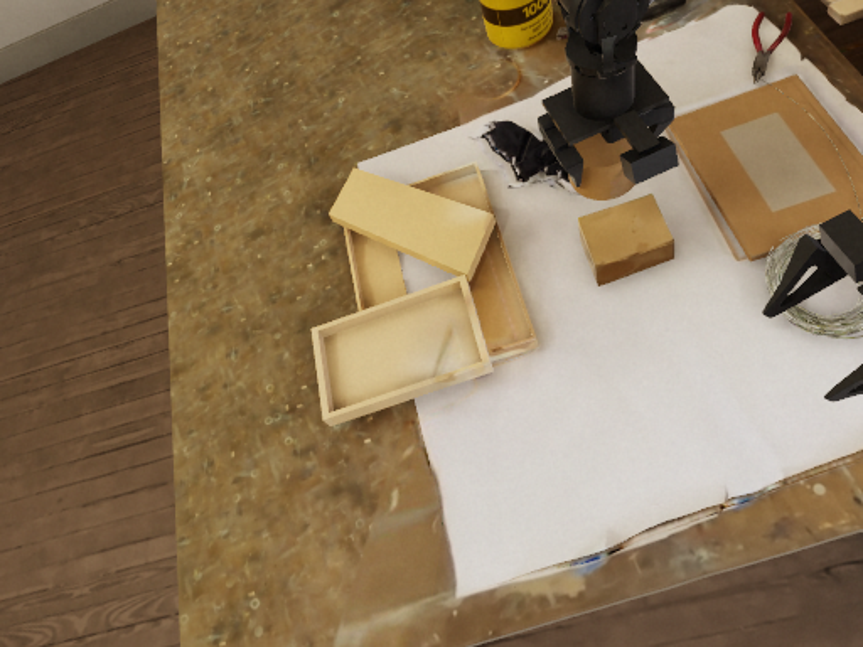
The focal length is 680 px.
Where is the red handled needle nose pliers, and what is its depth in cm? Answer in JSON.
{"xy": [762, 64], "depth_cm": 89.0}
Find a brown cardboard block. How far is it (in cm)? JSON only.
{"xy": [612, 238], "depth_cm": 77.6}
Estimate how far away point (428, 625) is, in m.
0.674
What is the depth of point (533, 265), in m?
0.844
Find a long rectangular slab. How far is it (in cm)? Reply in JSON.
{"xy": [449, 233], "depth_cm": 85.2}
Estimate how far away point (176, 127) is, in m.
1.169
